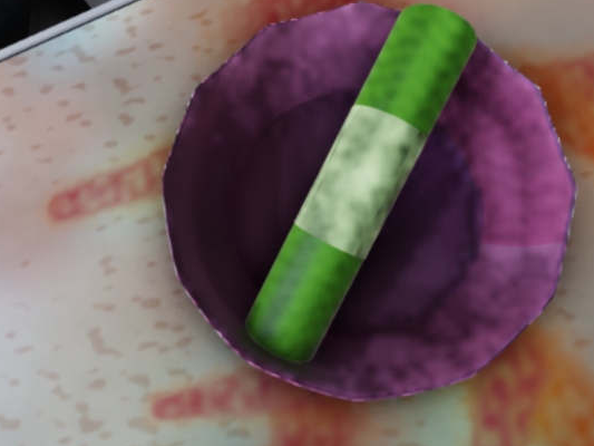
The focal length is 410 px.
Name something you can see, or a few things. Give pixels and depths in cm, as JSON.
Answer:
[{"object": "green small tube", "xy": [371, 172], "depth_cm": 6.9}]

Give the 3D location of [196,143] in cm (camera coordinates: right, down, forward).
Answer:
(-2.0, -1.6, 8.3)

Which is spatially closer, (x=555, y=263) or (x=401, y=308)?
(x=555, y=263)

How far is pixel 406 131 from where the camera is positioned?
0.226 feet

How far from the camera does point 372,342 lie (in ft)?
0.279

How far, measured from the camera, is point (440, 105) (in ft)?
0.234

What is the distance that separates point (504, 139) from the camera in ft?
0.274

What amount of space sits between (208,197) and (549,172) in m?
0.065

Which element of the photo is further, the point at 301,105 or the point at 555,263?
the point at 301,105

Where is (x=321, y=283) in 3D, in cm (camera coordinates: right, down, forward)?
(0.4, 1.0, 7.1)

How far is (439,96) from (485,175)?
0.089 feet

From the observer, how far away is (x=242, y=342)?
0.233ft

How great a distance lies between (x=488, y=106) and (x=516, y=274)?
3.4 cm

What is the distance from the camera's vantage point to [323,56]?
8.9 cm

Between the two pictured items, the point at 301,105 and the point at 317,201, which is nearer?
the point at 317,201

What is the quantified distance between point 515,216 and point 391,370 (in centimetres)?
3.9

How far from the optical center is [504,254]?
8.2cm

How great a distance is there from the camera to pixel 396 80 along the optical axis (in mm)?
69
